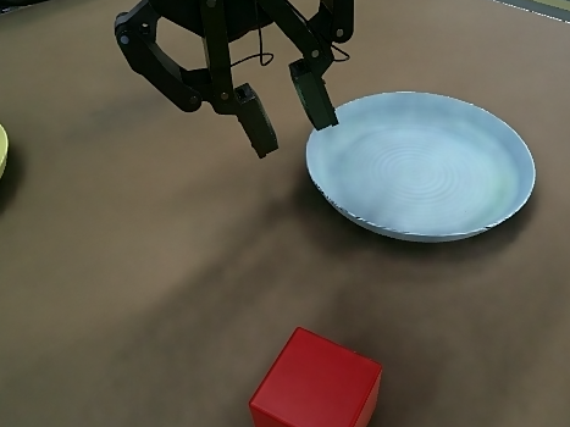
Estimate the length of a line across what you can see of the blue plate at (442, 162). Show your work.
Physical span: about 18.6 cm
Opposite edges: (305, 156), (534, 177)
Apparent span = sqrt((534 - 305)^2 + (177 - 156)^2) = 230 px
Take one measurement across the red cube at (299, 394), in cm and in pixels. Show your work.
Physical span: about 6.0 cm
Opposite edges: (263, 378), (365, 425)
Apparent span = sqrt((365 - 263)^2 + (425 - 378)^2) = 112 px
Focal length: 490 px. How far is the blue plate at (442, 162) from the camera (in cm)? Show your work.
Depth = focal length * physical span / apparent span = 490 * 18.6 / 230 = 39.6 cm
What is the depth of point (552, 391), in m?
0.29
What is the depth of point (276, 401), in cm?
23.2
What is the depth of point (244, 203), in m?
0.40
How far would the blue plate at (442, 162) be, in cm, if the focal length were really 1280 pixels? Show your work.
Depth = focal length * physical span / apparent span = 1280 * 18.6 / 230 = 103.5 cm
